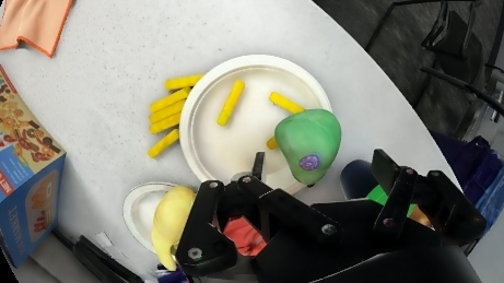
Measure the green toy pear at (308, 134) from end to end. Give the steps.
Actual span ≈ 6.7 cm
Edge pixels: (297, 112), (326, 170)
Span in the image = √((326 − 297)² + (170 − 112)²) = 65 px
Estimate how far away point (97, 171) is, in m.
0.221
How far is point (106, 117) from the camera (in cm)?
20.6
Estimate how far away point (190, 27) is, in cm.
19.8
